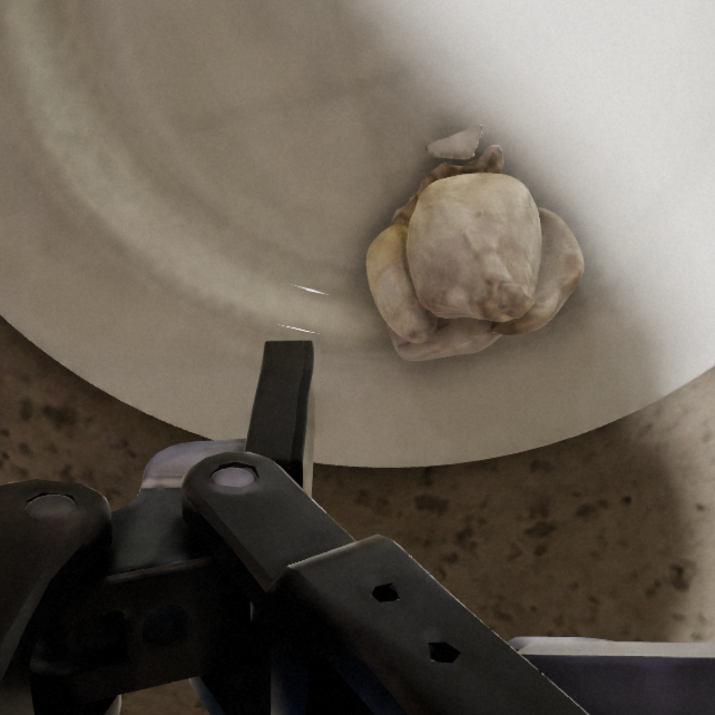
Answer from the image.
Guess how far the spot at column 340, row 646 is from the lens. 94 mm
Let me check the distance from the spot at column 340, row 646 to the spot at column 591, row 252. 178 mm
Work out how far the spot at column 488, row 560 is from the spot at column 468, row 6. 154 mm
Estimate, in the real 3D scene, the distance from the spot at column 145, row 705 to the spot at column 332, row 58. 204 mm
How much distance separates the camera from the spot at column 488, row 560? 315 mm
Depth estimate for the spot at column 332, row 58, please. 238 mm
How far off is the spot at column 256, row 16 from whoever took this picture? 234 mm
